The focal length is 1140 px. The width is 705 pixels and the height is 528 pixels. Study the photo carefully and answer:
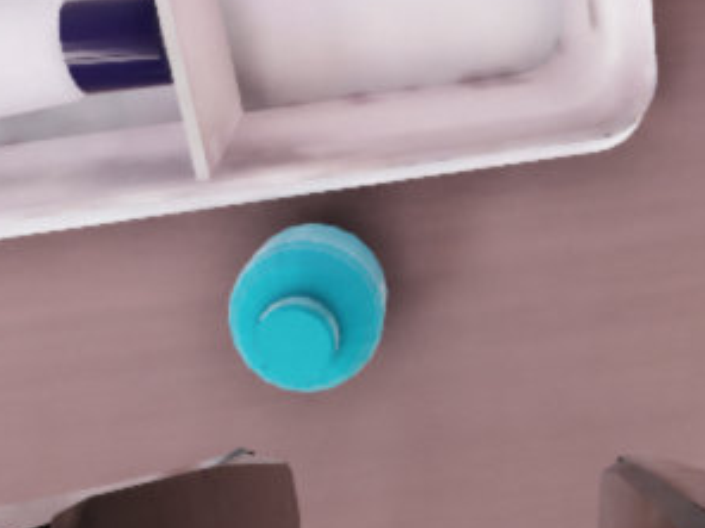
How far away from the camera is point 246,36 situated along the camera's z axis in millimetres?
208

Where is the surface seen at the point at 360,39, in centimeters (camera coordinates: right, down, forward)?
(0.2, -3.9, 20.7)

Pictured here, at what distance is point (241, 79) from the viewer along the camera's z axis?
209 mm

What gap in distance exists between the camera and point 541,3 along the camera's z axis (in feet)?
0.67

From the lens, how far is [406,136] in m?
0.18

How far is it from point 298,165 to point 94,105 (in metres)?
0.05

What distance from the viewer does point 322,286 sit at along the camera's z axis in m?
0.19

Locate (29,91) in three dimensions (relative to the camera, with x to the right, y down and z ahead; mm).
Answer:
(-52, -27, 196)

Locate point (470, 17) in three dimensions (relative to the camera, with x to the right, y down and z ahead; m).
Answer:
(0.021, -0.043, 0.205)

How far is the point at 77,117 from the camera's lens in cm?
21.2

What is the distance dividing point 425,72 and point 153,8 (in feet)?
0.15

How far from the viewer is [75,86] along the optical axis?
0.20 metres

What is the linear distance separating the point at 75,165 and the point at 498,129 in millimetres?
70

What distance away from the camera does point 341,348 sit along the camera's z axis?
188mm

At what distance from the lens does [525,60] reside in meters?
0.20
